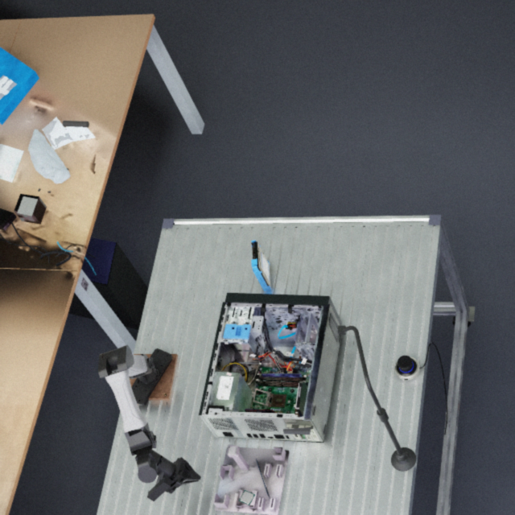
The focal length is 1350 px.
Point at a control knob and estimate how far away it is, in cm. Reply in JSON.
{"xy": [409, 372], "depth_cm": 421.9}
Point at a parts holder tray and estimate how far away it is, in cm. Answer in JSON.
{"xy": [236, 475], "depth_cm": 422.1}
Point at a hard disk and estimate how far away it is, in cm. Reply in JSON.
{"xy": [264, 265], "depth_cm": 451.0}
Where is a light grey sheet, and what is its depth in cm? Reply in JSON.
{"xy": [49, 158], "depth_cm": 512.0}
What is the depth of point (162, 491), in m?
4.025
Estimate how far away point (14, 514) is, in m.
5.244
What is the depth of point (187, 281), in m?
4.671
